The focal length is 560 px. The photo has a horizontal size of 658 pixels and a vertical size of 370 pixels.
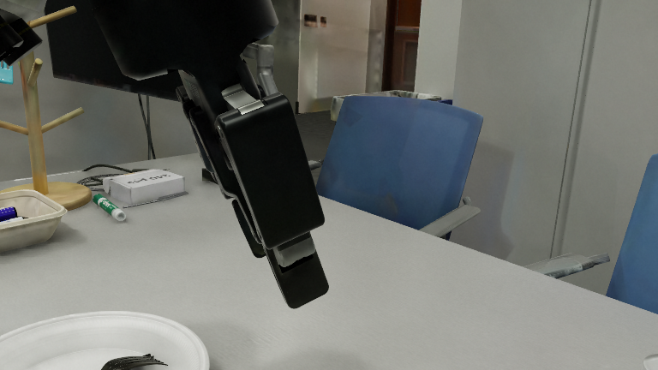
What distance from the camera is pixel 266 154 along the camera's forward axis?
0.208m

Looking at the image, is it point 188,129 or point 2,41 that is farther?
point 188,129

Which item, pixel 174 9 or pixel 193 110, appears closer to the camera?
pixel 174 9

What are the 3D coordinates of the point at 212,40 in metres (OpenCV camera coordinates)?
(-0.047, -0.058, 0.222)

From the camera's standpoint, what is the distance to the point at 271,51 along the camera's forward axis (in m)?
1.237

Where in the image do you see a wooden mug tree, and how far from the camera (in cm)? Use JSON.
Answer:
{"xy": [73, 196], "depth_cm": 100.2}

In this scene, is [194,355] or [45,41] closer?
[194,355]

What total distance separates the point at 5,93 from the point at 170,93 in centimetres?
70.9

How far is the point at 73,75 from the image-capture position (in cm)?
139.5

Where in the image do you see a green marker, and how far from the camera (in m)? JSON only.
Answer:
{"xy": [110, 207], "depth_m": 0.949}

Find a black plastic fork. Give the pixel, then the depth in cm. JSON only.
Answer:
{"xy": [139, 362], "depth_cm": 52.2}

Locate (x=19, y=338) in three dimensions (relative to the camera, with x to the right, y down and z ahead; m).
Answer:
(-0.302, 0.150, 0.542)

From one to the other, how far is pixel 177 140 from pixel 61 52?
0.645 m

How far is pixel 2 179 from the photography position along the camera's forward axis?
5.343ft

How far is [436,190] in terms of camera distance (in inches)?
54.94

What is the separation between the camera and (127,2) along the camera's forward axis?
21.6 cm

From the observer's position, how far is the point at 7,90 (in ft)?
5.198

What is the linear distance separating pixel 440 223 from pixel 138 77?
1.057 meters

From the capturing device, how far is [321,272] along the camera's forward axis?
0.870 ft

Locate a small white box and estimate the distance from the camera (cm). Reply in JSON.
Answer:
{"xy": [166, 185], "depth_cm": 105.9}

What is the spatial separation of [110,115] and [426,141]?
103.7 centimetres
